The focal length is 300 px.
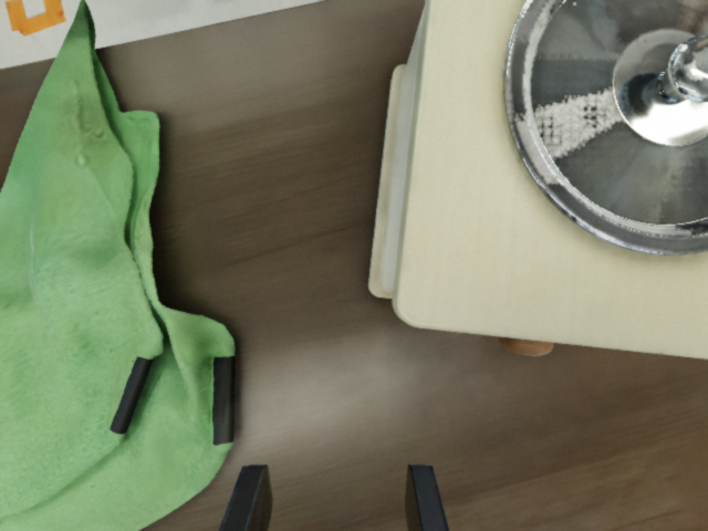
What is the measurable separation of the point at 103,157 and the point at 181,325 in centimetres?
10.9

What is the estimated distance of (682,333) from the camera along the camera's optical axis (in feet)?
0.296

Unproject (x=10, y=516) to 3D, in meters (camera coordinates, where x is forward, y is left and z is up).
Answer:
(0.181, 0.207, -0.151)

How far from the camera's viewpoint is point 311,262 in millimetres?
196

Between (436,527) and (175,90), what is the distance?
258 mm

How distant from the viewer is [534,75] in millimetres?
90

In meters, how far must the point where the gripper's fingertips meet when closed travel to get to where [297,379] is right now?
0.097

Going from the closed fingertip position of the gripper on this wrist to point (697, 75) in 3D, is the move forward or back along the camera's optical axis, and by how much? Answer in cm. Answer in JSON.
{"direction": "back", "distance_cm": 2.3}

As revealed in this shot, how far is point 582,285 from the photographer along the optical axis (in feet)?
0.294

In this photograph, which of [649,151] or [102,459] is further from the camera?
[102,459]

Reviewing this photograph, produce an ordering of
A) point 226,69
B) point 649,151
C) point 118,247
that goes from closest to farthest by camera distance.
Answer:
point 649,151
point 118,247
point 226,69

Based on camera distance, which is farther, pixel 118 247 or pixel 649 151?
pixel 118 247

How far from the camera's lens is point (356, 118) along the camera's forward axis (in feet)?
0.658

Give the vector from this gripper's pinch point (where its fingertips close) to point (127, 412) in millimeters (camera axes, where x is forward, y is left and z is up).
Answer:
(75, 128, -14)

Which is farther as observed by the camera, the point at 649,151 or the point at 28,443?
the point at 28,443

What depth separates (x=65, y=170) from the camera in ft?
0.572

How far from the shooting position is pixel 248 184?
19.6 centimetres

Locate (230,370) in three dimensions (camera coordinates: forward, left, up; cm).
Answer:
(18.4, 7.5, -6.4)

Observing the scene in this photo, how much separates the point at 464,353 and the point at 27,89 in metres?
0.329

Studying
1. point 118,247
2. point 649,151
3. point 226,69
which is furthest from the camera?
point 226,69

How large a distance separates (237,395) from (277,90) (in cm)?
20.0

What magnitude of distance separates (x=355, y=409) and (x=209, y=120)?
0.211m

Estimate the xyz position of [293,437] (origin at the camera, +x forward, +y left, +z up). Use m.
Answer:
(0.191, 0.038, -0.109)

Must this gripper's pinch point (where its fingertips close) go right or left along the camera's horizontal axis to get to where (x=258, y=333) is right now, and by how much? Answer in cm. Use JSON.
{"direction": "left", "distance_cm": 5.6}

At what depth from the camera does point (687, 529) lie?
0.653 feet

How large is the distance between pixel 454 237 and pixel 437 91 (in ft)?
0.144

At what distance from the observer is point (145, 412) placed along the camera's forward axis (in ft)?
0.596
